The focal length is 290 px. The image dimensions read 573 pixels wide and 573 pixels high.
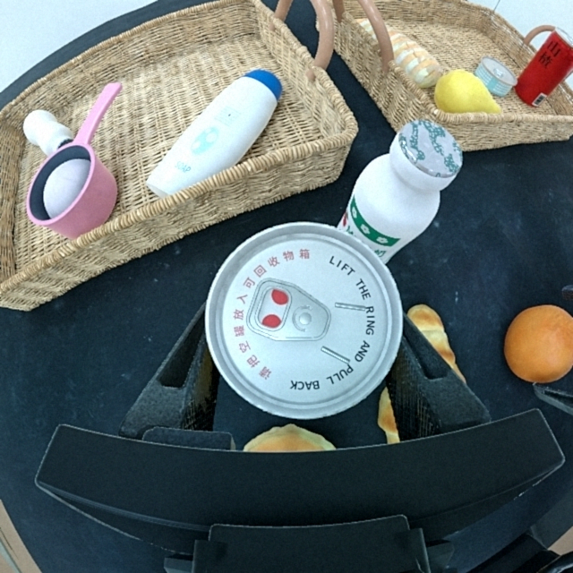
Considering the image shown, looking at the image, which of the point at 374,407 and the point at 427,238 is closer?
the point at 374,407

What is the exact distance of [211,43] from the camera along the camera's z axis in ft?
0.956

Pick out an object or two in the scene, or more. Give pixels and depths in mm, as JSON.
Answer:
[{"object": "small can", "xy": [500, 87], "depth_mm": 265}, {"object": "white bottle", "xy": [40, 135], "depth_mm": 221}, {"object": "drink can", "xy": [538, 73], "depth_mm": 224}, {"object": "pink saucepan", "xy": [103, 185], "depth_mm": 213}]

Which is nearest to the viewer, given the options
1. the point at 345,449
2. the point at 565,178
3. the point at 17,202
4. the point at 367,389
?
the point at 345,449

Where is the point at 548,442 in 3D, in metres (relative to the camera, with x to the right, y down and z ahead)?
(0.053, 0.032, 0.037)

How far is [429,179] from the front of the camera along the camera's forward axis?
10.9 cm

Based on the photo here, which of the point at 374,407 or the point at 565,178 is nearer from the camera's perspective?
the point at 374,407

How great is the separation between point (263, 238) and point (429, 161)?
0.079 m

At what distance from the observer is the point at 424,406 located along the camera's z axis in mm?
68

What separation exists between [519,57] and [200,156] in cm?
58.6

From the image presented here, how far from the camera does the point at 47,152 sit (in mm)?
228

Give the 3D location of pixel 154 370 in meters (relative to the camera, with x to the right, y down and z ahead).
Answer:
(-0.110, 0.070, 0.222)

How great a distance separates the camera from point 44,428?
0.206 metres

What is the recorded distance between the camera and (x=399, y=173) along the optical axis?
0.118 metres

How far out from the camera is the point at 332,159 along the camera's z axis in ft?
0.697

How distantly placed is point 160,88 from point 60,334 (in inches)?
11.71

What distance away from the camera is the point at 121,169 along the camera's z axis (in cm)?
25.0

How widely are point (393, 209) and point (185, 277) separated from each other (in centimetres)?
17.3
